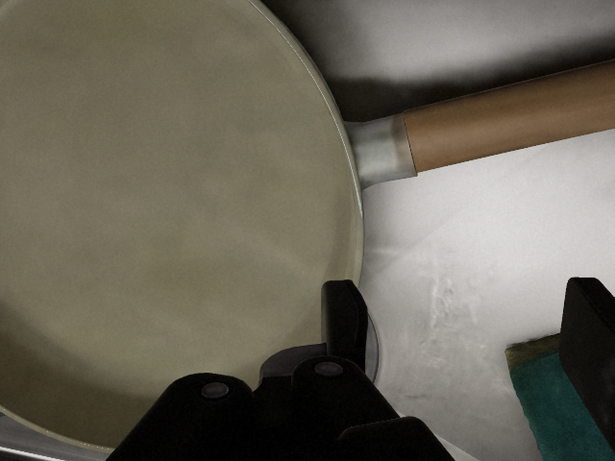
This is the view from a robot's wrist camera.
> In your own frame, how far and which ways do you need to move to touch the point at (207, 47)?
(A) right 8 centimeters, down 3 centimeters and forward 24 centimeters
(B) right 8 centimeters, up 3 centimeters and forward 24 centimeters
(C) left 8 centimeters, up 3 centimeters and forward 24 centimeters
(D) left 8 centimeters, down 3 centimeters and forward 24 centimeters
(C) left 8 centimeters, up 3 centimeters and forward 24 centimeters
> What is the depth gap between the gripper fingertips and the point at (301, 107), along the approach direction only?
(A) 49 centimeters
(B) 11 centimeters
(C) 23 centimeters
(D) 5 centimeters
(C) 23 centimeters
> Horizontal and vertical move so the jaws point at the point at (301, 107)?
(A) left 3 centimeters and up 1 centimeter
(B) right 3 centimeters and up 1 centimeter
(A) left 3 centimeters and up 1 centimeter
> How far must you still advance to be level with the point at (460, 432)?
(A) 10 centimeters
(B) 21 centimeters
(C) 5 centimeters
(B) 21 centimeters
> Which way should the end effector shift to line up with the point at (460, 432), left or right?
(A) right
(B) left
(A) right
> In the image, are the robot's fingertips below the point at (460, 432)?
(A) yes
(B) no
(B) no
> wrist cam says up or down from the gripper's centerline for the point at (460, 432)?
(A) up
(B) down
(B) down
